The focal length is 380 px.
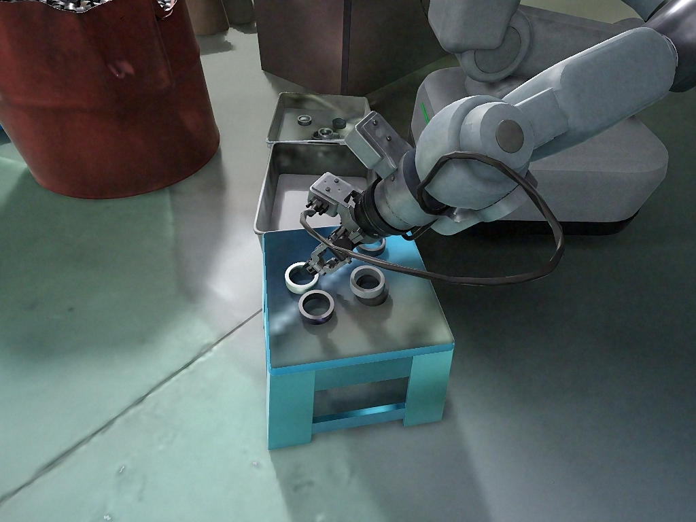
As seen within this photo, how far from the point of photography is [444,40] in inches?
32.66

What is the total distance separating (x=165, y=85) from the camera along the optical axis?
94.7 cm

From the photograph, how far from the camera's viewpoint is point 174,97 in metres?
1.008

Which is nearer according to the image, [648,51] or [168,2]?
[648,51]

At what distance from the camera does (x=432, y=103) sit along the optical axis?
41.23 inches

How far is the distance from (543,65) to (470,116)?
76.1 cm

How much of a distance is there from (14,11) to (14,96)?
0.206 meters

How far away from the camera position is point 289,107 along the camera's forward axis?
148.6 cm

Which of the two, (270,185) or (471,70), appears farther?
(270,185)

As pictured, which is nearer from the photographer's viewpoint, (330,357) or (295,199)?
(330,357)

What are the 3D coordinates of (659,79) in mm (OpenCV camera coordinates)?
(288, -168, 351)

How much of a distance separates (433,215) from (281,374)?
1.018ft

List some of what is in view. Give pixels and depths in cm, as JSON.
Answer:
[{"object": "large red bin", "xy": [129, 88], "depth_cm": 87.9}, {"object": "metal ring", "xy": [294, 268], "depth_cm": 61.1}]

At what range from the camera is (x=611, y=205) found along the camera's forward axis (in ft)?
3.075

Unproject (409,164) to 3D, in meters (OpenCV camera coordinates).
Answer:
(0.060, -0.094, 0.369)

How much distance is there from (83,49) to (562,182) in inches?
42.34

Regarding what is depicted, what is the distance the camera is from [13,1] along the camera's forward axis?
3.288 feet

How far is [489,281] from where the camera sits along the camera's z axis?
9.19 inches
